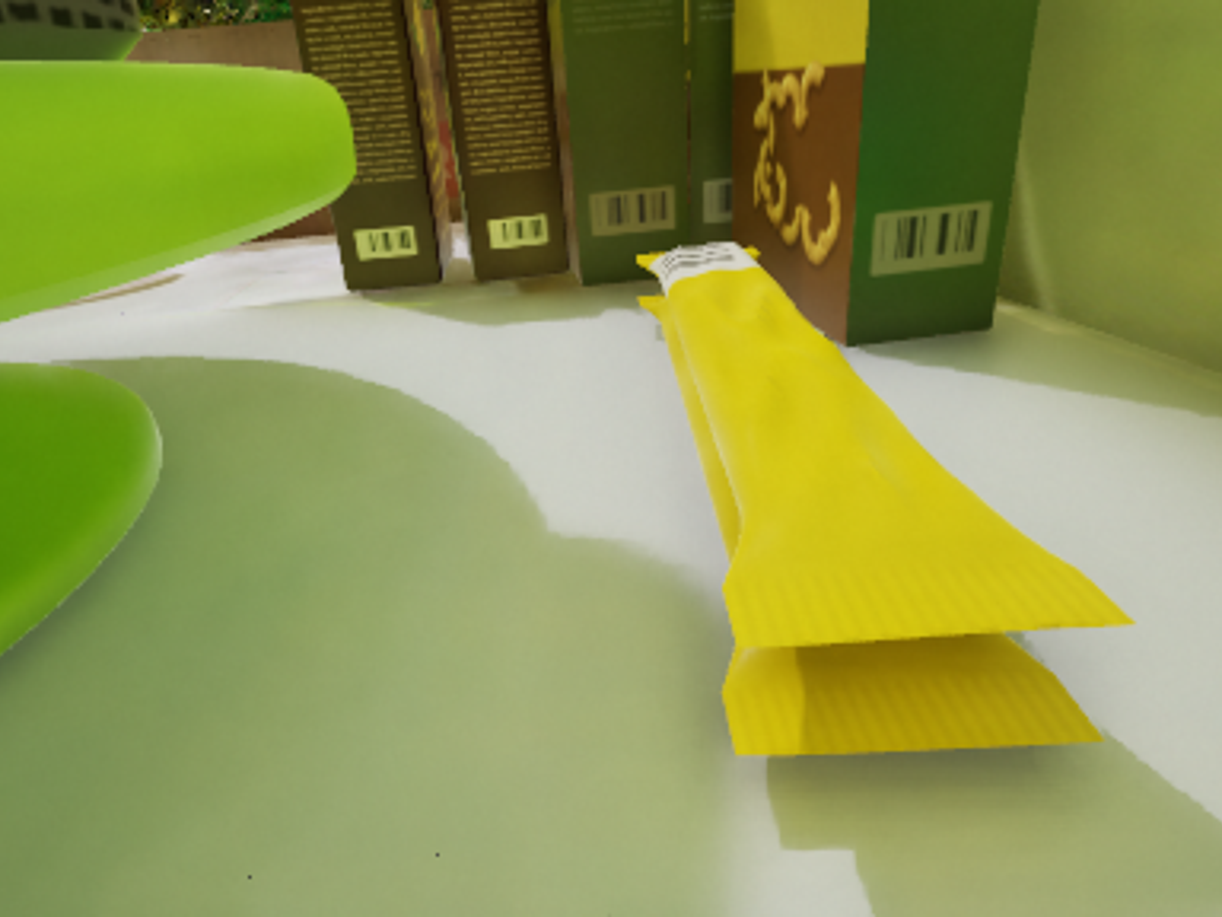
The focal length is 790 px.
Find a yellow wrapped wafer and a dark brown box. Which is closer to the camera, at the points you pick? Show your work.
Yellow wrapped wafer: at (787, 434), depth: about 9.6 cm
Dark brown box: at (513, 33), depth: about 26.3 cm
Compare the depths: 9.6 < 26.3
Closer: yellow wrapped wafer
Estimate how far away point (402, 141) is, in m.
0.276
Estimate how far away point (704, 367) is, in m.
0.125
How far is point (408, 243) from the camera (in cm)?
29.1
